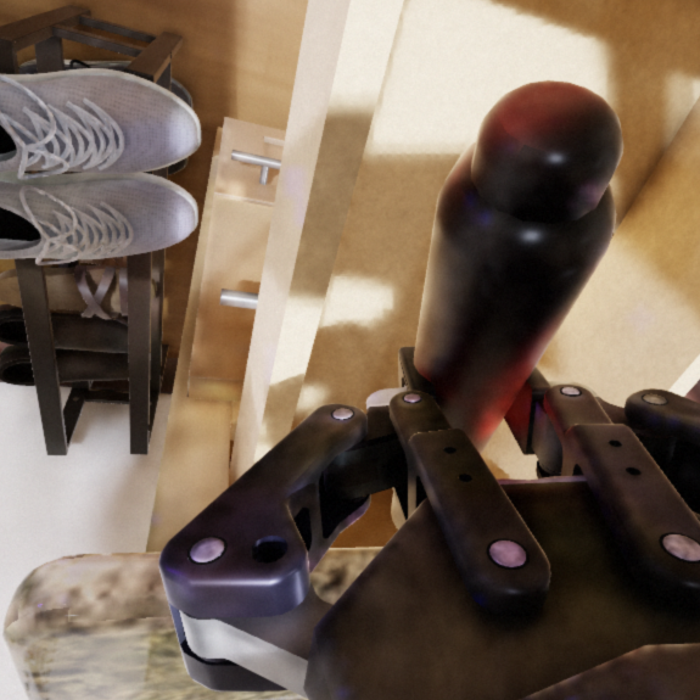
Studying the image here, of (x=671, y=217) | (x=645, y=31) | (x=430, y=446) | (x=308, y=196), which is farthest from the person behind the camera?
(x=671, y=217)

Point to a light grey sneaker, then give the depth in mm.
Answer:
(66, 135), 483 mm

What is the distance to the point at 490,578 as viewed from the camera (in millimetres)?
66

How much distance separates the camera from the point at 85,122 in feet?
1.598

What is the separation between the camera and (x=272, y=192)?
0.554 metres

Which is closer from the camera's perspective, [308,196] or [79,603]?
[308,196]

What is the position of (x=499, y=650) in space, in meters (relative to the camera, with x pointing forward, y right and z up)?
(0.063, 0.020, -0.039)

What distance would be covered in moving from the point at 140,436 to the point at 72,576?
75.6cm

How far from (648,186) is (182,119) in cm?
46.9

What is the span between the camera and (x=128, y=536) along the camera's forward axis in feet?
2.667

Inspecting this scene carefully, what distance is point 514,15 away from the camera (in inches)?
6.90

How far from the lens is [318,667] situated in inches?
2.54

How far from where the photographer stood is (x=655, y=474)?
0.084m

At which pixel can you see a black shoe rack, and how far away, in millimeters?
[152,358], 958 millimeters

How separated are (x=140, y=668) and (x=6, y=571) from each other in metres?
0.721

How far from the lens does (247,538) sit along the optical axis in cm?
8.1

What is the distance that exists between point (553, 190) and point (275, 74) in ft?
2.903

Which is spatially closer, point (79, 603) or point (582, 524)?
point (582, 524)

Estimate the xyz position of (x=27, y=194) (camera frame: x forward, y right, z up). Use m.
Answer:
(0.532, -0.343, 0.166)
